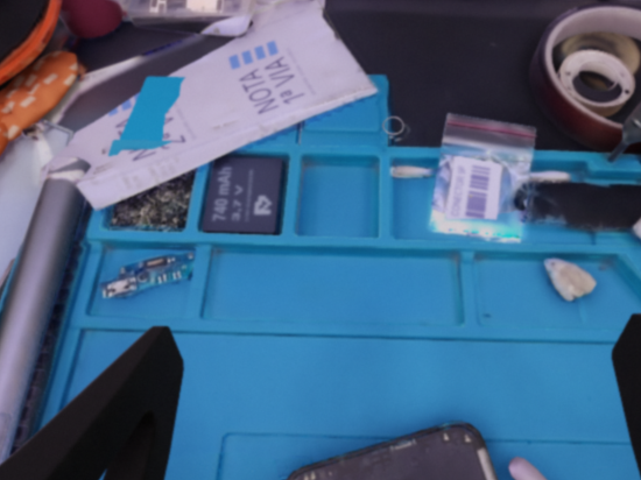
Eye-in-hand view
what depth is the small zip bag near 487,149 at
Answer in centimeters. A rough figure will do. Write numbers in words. twenty-two centimetres
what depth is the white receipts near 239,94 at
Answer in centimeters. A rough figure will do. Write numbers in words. twenty-five centimetres
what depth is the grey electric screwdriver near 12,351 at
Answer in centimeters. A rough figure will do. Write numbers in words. nineteen centimetres
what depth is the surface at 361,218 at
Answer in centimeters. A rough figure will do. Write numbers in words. twenty-two centimetres
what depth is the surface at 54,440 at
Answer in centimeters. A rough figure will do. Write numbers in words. seven centimetres
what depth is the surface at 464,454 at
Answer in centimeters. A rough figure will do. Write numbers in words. seventeen centimetres
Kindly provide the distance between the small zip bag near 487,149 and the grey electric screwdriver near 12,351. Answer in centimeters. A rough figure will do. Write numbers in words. twenty-one centimetres
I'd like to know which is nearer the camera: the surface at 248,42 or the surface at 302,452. the surface at 302,452
